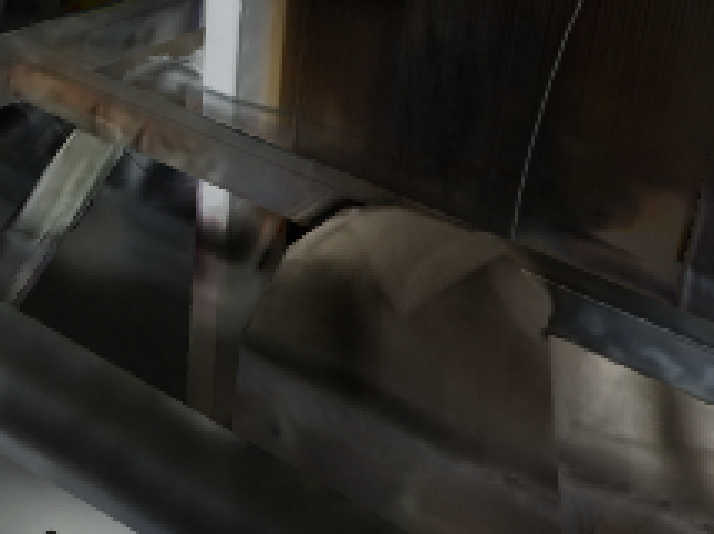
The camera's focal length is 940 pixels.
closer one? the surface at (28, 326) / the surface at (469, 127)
surface at (28, 326)
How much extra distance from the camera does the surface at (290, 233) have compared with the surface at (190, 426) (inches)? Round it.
19
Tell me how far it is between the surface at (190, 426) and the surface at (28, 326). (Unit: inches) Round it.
2
